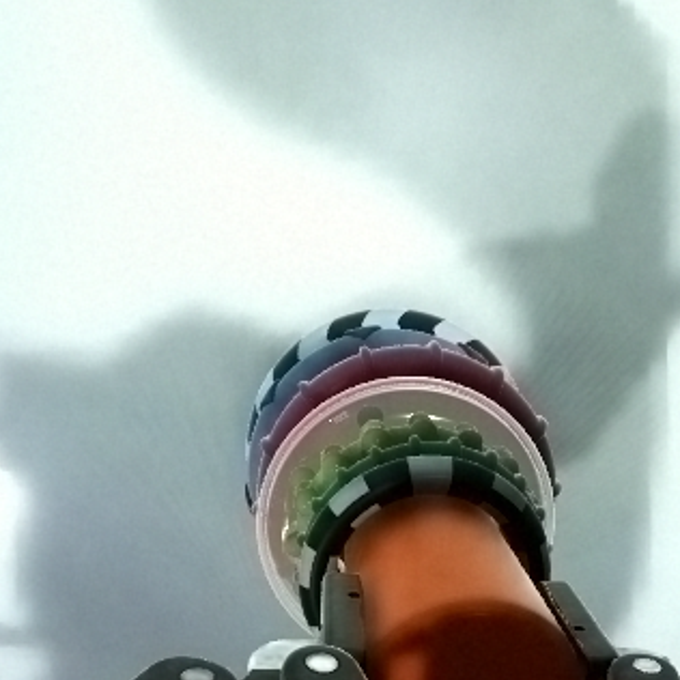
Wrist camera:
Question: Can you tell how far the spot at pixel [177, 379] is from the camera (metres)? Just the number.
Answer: 0.324

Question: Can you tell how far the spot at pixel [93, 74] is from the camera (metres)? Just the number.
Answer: 0.307

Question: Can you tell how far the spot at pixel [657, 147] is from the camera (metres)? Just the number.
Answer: 0.318

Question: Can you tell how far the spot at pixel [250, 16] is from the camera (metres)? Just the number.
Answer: 0.307

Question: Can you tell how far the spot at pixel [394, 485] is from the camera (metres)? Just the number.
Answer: 0.177

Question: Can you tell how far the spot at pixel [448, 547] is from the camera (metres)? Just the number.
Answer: 0.149

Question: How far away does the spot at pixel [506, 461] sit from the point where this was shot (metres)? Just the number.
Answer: 0.199

